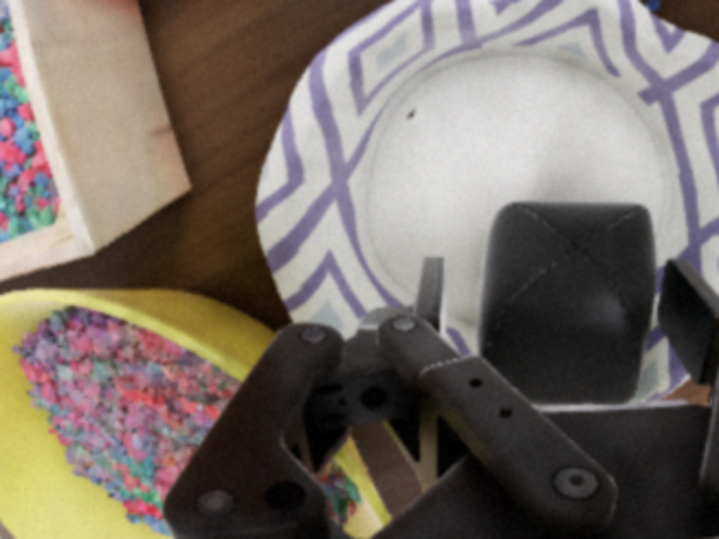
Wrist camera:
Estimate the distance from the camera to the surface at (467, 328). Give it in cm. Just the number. 19.4
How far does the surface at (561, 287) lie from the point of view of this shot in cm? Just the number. 13.7
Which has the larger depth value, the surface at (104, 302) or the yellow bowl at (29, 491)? yellow bowl at (29, 491)
